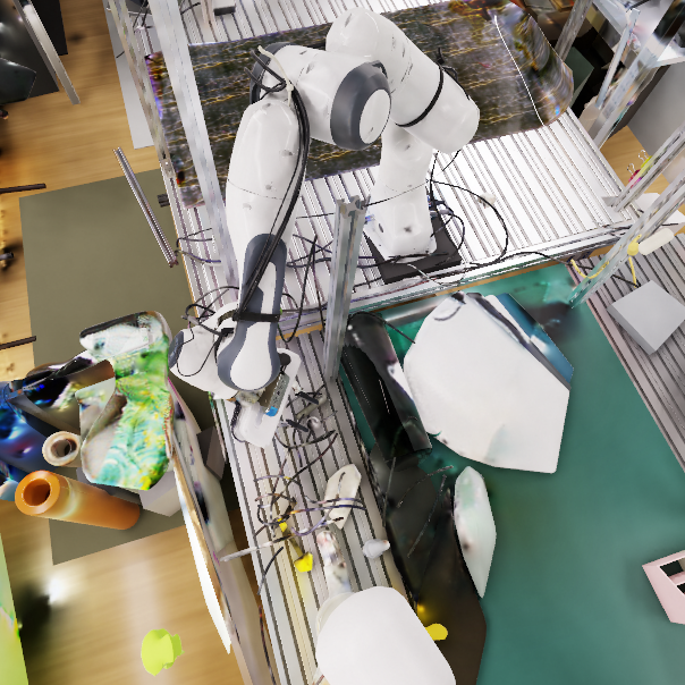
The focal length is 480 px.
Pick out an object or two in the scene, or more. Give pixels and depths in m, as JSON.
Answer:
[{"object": "flat white panel", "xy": [489, 374], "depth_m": 1.131}, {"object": "orange roll", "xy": [49, 500], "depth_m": 1.068}]

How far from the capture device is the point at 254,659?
1117mm

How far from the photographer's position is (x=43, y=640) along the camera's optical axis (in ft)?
4.69

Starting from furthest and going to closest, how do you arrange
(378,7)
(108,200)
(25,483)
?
1. (108,200)
2. (378,7)
3. (25,483)

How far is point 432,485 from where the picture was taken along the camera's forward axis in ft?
3.37

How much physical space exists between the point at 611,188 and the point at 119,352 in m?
1.39

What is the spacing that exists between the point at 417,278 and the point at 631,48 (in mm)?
1017

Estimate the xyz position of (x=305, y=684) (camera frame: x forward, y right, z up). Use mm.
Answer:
(872, -71, -648)

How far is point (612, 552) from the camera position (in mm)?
1001

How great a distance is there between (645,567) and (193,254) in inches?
48.02

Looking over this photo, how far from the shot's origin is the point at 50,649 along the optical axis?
141.9cm

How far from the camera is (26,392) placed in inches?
47.98

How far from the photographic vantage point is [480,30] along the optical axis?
161.6 centimetres

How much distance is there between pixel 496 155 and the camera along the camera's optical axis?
1.39 metres

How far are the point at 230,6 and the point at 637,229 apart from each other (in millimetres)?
1389

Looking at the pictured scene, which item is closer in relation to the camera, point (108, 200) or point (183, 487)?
point (183, 487)

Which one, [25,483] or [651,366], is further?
[651,366]

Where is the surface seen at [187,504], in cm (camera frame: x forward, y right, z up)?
(113.5, -38.0, -39.7)
